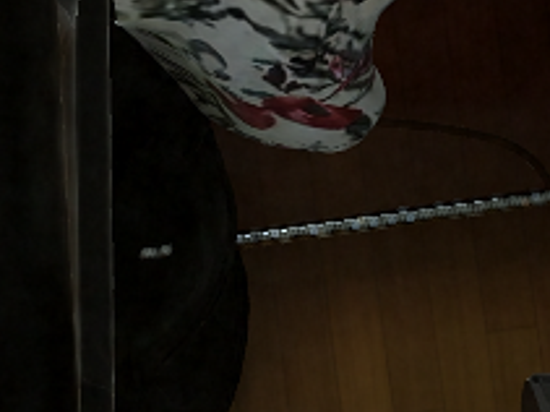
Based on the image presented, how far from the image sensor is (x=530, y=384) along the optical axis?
89mm

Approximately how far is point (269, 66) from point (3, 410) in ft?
2.456

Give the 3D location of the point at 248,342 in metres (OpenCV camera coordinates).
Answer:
(-0.027, 0.140, 1.522)

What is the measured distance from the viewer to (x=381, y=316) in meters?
1.532

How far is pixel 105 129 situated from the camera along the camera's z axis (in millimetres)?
110

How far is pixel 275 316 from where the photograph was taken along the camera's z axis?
1525mm

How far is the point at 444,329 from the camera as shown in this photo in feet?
5.039

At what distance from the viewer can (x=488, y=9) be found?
1.558 m

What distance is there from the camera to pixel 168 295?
55.72 inches

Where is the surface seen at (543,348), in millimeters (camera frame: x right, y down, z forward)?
(275, 146, 1542)

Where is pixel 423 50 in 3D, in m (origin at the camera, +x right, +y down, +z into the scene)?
(0.153, -0.160, 1.551)

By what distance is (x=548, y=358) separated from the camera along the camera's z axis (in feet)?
5.058

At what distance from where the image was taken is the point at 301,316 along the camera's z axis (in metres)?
1.527
